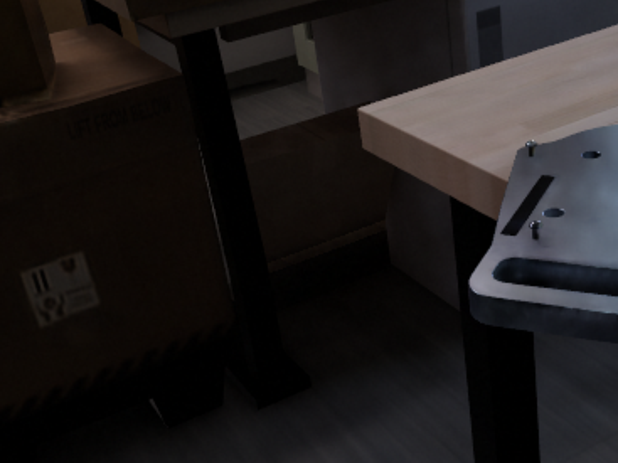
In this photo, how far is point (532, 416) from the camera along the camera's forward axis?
1079 millimetres

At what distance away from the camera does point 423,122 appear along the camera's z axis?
2.979ft

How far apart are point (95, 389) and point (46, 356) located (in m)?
0.109

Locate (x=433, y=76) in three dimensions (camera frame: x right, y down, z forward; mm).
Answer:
(223, -278, 1768)

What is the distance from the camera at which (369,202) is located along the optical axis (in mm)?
2064

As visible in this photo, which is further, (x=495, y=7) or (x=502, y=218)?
(x=495, y=7)

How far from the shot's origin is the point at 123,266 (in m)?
1.632

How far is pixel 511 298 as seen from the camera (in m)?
0.574

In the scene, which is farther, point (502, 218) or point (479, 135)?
point (479, 135)

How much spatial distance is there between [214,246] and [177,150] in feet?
0.610

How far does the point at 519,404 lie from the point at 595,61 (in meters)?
0.375

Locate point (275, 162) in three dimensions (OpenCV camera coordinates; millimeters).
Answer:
(-61, -126, 1828)

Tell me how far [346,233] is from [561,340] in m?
0.519

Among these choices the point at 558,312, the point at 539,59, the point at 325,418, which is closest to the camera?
the point at 558,312

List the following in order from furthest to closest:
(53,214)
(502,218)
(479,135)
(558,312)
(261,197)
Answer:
(261,197) → (53,214) → (479,135) → (502,218) → (558,312)

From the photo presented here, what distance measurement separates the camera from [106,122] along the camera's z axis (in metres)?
1.534

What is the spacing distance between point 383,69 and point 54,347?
80.5 cm

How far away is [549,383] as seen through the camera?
1.724m

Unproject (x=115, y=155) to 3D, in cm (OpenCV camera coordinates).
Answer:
(-29.7, -11.7, 155.8)

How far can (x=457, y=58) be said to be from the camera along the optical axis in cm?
167.9

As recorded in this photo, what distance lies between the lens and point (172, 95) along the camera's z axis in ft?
5.133

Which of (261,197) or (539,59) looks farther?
(261,197)

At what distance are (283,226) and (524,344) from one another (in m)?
0.993
